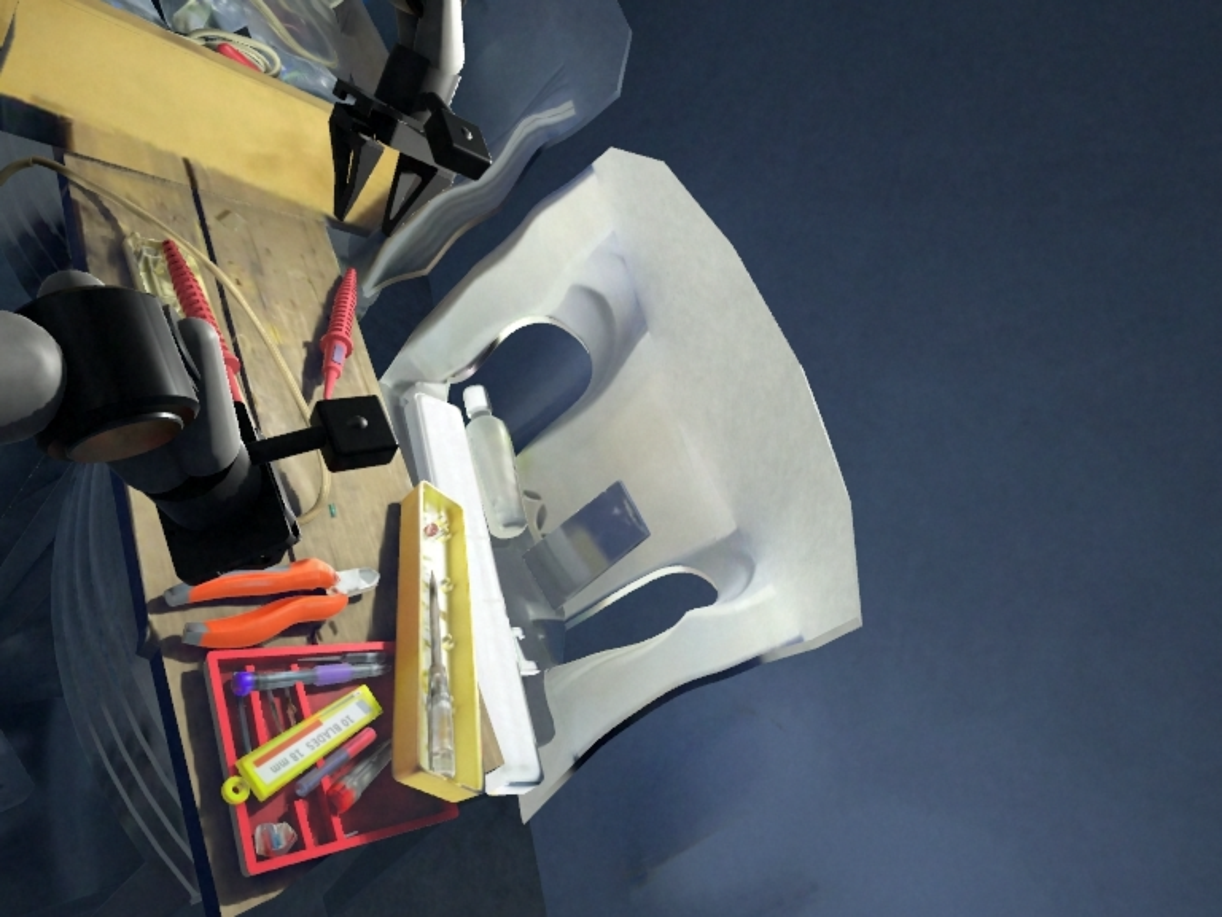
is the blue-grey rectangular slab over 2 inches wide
Yes.
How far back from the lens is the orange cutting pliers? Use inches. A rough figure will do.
The depth is 23 inches.
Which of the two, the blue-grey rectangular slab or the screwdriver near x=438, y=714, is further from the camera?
I think the blue-grey rectangular slab.
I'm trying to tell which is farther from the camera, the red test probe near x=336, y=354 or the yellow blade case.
The more distant is the red test probe.
